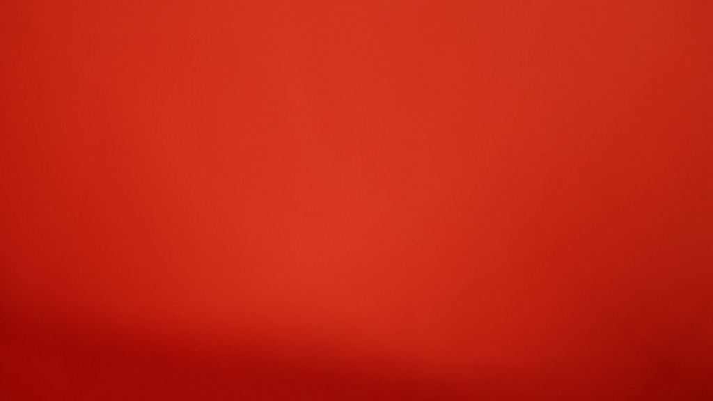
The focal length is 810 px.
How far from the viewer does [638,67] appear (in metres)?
0.084

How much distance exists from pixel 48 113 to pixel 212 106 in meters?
0.020

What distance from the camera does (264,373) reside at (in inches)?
5.13

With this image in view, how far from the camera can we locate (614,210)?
0.095 m

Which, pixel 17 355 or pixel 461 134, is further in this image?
pixel 461 134

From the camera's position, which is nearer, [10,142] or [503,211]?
[10,142]

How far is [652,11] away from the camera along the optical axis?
0.263 ft

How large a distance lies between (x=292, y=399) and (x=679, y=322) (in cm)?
7.0

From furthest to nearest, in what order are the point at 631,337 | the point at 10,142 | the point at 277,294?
the point at 277,294
the point at 631,337
the point at 10,142

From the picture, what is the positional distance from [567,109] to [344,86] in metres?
0.026

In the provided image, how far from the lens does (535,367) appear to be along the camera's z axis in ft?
0.392

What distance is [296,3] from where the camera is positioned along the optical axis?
0.297 ft

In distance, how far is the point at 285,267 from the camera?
117 mm

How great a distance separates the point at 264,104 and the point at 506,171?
3.1cm

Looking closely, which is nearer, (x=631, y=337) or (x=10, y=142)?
(x=10, y=142)

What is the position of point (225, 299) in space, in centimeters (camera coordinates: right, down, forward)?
(-1.8, 1.4, 11.5)

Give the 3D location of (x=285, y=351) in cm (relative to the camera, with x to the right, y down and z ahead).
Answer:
(-1.1, 2.4, 12.9)

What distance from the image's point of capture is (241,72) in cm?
9.4

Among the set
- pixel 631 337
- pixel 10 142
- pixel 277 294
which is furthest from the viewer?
pixel 277 294

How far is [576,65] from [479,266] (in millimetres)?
36

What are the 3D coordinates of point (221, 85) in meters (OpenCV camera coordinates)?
(-0.016, -0.013, 0.094)

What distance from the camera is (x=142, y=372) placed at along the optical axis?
10.7 cm

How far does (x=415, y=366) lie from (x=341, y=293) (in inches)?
0.83
